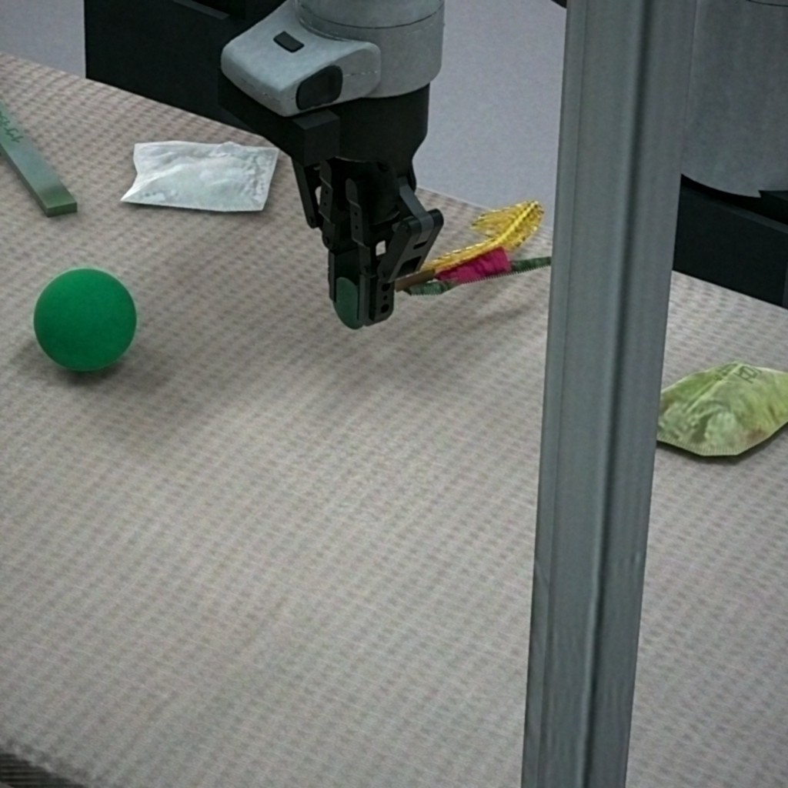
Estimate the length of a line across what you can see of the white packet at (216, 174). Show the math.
Real size ≈ 9.6 cm
Opposite edges: (135, 167), (270, 180)
Size in the image = sqrt((270 - 135)^2 + (180 - 167)^2) = 136 px
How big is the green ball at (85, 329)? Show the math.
Real size ≈ 6.4 cm
Opposite edges: (85, 267), (85, 370)
Size in the image = 370 - 267 = 103 px
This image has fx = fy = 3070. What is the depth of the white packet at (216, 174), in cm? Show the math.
Distance from the camera = focal length * real size / size in the image = 3070 * 9.6 / 136 = 216.7 cm
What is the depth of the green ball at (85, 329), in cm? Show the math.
Distance from the camera = focal length * real size / size in the image = 3070 * 6.4 / 103 = 190.8 cm
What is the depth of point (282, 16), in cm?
180.1
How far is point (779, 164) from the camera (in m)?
2.115
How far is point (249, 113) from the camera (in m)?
1.805
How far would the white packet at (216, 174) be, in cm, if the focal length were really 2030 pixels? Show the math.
Distance from the camera = focal length * real size / size in the image = 2030 * 9.6 / 136 = 143.3 cm
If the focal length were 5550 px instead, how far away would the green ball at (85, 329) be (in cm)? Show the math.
Distance from the camera = focal length * real size / size in the image = 5550 * 6.4 / 103 = 344.9 cm
